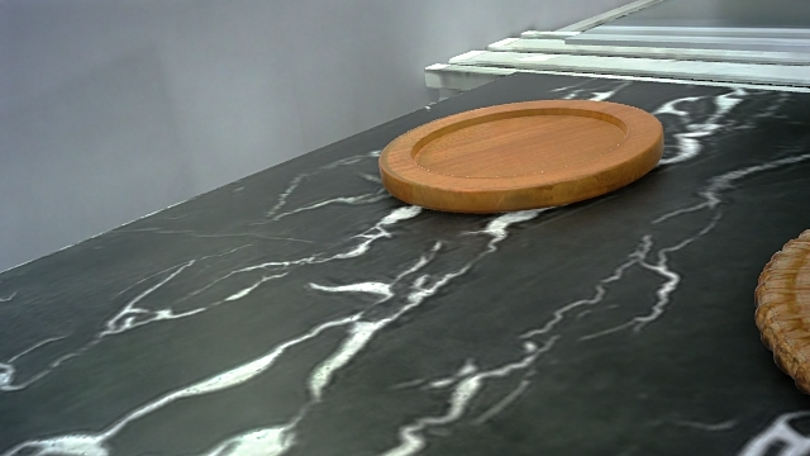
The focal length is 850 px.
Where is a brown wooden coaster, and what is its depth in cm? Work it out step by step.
Position in the image: (515, 161)
Endpoints: (381, 172), (662, 140)
Size in the image = √((662 - 381)² + (172 - 140)²) = 283 px
Physical size ≈ 8.4 cm
Distance = focal length × physical size / size in the image = 850 × 8.4 / 283 = 25.2 cm
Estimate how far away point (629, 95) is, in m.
0.330
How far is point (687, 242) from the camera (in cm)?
20.4
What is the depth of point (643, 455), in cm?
13.6
